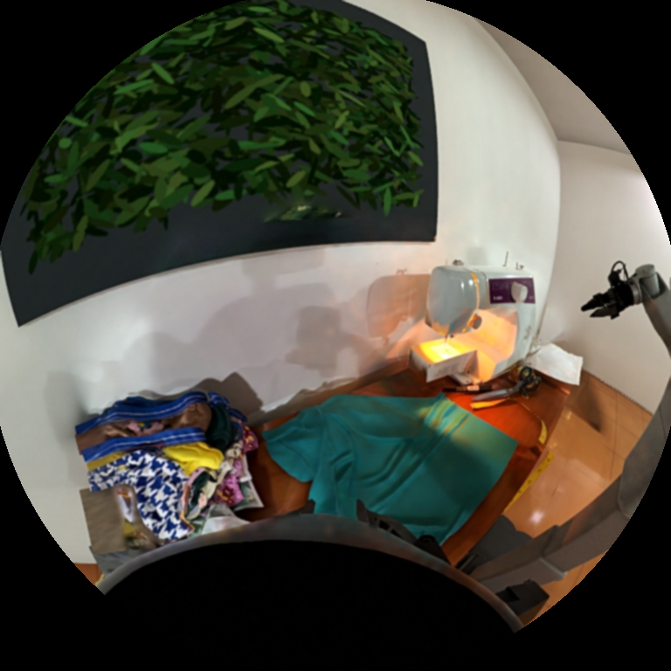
the surface at <521, 342> range from camera ... 51.7 cm
distance from camera to the black handled scissors near <519, 385> ... 50.6 cm
the yellow cloth near <183, 456> depth from viewpoint ... 24.6 cm
the white sheet near <543, 358> observed depth ... 55.5 cm
